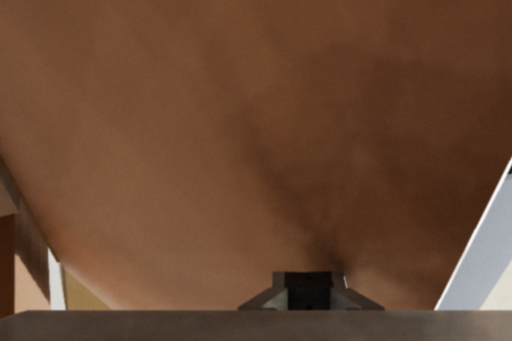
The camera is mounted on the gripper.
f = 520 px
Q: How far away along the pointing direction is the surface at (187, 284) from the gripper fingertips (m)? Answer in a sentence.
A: The surface at (187, 284) lies ahead of the gripper tips, along the gripper axis, by 0.12 m.
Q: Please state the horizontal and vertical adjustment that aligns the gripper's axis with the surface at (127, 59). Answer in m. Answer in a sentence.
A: In the tool frame, pointing the fingers straight at the surface at (127, 59) calls for a shift of 0.07 m to the left and 0.09 m up.
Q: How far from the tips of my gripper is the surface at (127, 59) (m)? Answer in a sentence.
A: The gap from the gripper tips to the surface at (127, 59) is around 0.12 m.
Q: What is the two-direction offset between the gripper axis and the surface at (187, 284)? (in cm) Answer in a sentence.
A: Aligning the claw with the surface at (187, 284) in the end effector's frame takes 7 cm to the left and 6 cm down.
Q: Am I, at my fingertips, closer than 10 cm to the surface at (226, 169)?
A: yes
